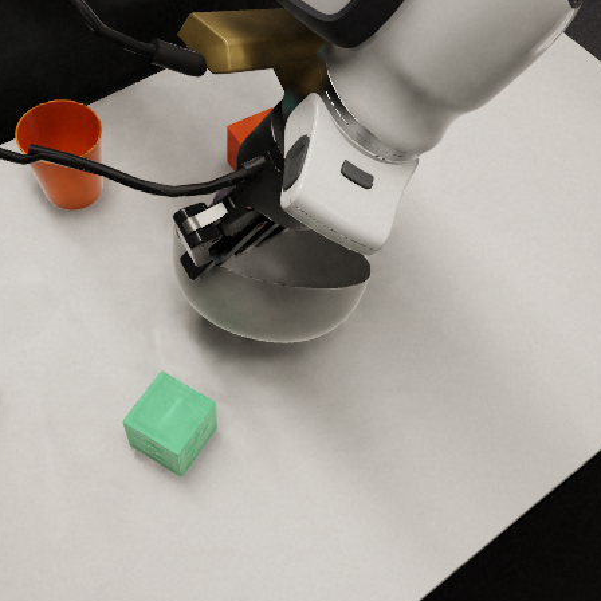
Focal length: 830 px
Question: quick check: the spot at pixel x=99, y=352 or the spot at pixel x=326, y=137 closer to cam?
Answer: the spot at pixel x=326, y=137

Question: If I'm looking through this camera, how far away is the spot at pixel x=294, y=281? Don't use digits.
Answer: seventy-nine centimetres

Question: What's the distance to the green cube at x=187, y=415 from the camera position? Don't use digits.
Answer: sixty-seven centimetres

